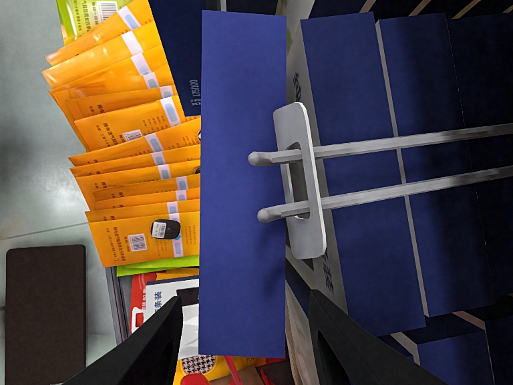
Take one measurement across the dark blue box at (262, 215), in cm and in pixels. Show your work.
Real size ≈ 12.6 cm
Endpoints: (261, 357), (265, 14)
Size in pixels = √((265 − 261)² + (357 − 14)²) = 343 px
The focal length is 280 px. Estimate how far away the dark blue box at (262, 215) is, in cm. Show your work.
Distance = focal length × real size ÷ size in pixels = 280 × 12.6 ÷ 343 = 10.3 cm
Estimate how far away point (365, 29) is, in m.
0.110
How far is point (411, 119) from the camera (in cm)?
11.7
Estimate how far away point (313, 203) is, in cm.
7.9
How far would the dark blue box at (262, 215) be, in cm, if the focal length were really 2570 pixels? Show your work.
Distance = focal length × real size ÷ size in pixels = 2570 × 12.6 ÷ 343 = 94.4 cm
